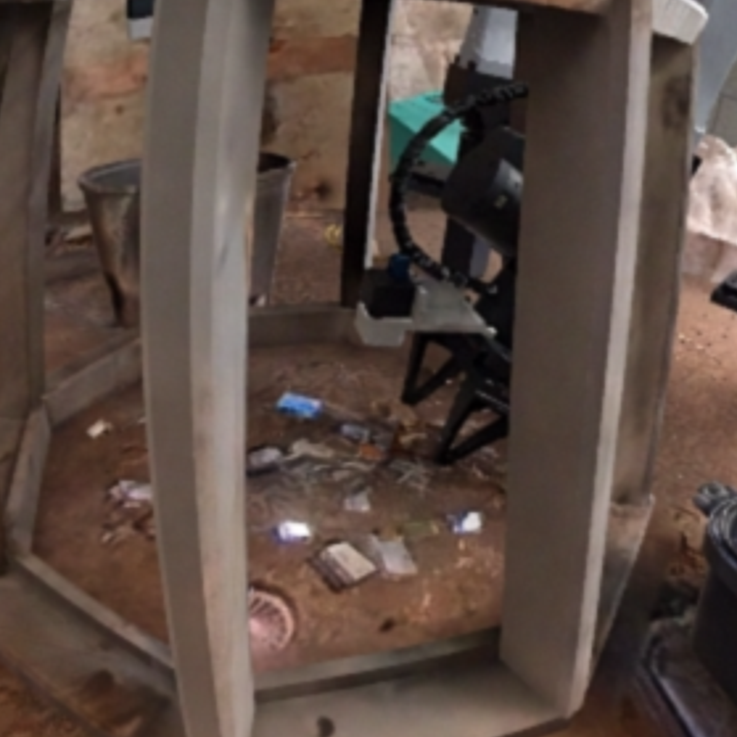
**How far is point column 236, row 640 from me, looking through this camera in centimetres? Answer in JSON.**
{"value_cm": 26.1}

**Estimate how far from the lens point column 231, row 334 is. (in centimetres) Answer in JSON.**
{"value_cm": 22.1}

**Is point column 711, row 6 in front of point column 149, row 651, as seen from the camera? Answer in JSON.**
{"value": false}

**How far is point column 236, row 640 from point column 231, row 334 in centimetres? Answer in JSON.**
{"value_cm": 12.7}

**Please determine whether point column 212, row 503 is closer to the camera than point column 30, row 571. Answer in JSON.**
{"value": true}

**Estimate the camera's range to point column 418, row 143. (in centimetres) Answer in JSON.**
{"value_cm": 38.6}

